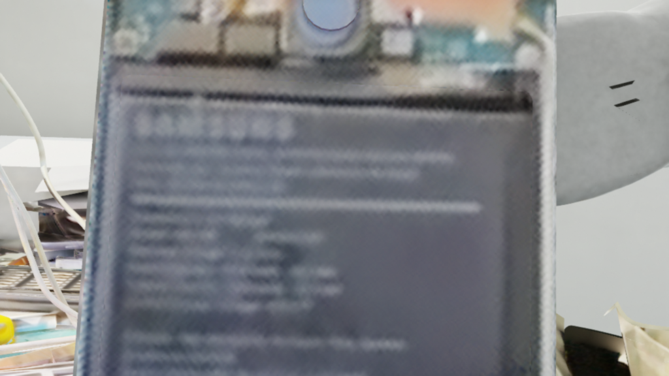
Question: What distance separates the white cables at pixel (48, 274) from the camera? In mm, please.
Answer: Its depth is about 439 mm.

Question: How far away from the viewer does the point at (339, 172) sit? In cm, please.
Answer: 11.5 cm.

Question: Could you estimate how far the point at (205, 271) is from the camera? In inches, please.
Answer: Its depth is about 4.5 in.

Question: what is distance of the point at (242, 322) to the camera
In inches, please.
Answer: About 4.4 in.

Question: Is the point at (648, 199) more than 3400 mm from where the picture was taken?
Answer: Nope

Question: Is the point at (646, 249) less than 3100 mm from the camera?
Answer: Yep

